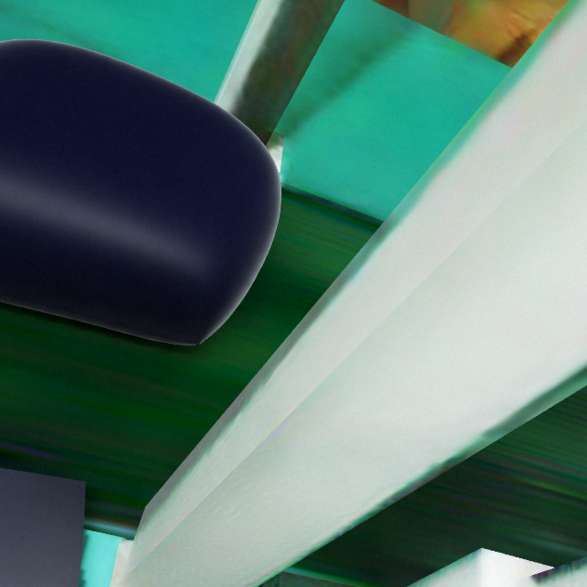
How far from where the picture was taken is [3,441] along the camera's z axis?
16.97 inches

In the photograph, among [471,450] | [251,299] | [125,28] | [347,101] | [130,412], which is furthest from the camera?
[347,101]

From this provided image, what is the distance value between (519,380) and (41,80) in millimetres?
378

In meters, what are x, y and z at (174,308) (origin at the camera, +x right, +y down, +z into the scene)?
(-0.076, 0.010, 0.451)

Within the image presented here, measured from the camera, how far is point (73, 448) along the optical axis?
44.7 cm

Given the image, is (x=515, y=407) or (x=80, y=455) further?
(x=80, y=455)

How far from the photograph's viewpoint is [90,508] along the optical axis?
432 millimetres

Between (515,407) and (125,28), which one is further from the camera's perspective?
(125,28)

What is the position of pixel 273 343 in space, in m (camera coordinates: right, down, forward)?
(-0.016, 0.039, 0.556)

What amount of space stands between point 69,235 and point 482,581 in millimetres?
296

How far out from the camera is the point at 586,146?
135 mm

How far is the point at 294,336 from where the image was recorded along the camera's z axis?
0.268 meters

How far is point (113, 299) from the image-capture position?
0.444 m

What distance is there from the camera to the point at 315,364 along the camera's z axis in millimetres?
227

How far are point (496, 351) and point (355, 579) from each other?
345mm

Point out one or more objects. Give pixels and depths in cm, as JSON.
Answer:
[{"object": "post", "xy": [424, 318], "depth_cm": 18.1}]

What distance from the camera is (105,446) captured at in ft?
1.496

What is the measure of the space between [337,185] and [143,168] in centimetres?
27.0
